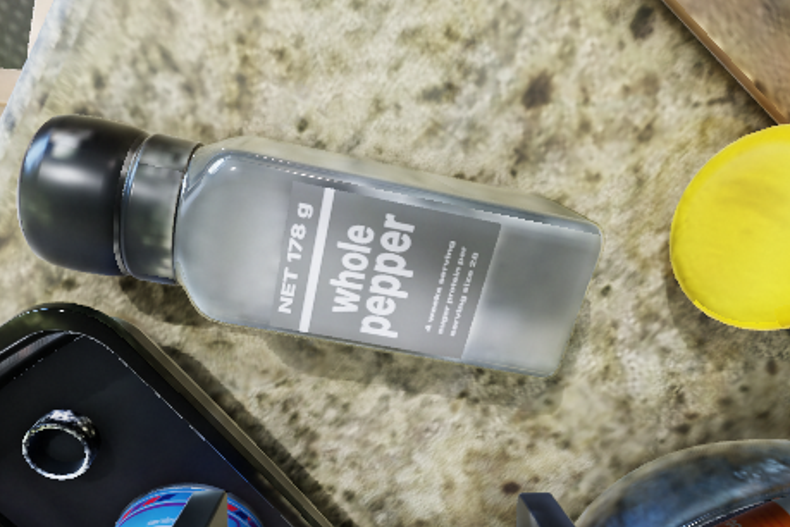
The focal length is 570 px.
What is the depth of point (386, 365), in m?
0.245
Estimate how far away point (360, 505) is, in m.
0.273
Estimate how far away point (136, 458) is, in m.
0.254
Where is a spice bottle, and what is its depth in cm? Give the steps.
Position in the image: (334, 226)
Endpoints: (177, 216), (584, 302)
Size in pixels = sqrt((584 - 177)**2 + (302 - 216)**2) = 416 px
Real size ~ 12.6 cm
Distance from the camera = focal length * real size / size in pixels = 570 * 12.6 / 416 = 17.3 cm
